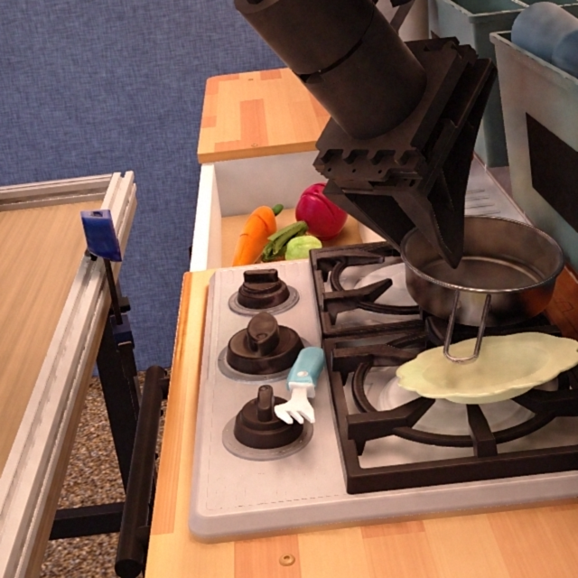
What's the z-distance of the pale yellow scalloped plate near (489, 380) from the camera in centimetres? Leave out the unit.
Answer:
46.9
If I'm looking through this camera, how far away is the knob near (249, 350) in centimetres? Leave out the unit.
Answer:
53.9
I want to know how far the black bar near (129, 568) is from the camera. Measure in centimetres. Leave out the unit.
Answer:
48.4
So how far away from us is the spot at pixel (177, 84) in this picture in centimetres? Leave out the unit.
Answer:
139.5
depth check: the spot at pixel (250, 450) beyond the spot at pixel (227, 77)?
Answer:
no
